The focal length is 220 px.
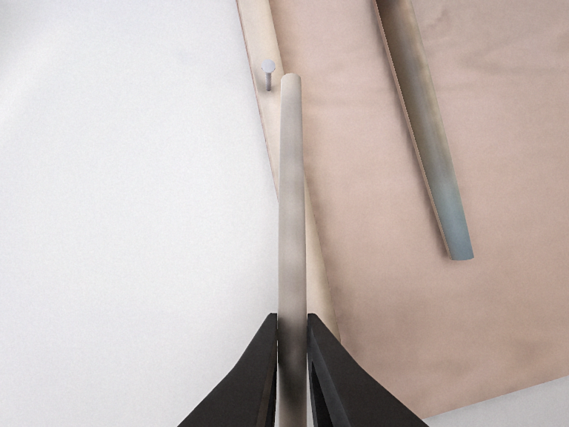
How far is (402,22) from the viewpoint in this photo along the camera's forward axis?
137 millimetres

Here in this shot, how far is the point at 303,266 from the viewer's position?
7.7 centimetres

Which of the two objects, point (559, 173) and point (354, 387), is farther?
point (559, 173)

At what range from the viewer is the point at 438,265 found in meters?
0.15

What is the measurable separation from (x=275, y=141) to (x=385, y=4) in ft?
0.38

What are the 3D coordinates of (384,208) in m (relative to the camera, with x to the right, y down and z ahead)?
(0.069, -0.003, 0.150)

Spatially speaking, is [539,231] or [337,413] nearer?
[337,413]

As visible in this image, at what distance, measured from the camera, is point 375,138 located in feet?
0.50

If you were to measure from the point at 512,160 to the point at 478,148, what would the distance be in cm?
2.7

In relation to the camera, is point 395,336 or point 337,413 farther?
point 395,336

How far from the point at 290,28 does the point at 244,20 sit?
35 mm

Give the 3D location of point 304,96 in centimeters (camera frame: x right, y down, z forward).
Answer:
(1.4, -8.2, 15.1)

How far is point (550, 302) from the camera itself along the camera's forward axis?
0.505 ft

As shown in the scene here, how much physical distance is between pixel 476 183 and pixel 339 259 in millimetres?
114

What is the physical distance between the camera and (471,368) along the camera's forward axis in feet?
0.48

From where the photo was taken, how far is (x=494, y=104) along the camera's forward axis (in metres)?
0.16

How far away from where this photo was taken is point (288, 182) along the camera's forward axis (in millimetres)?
78
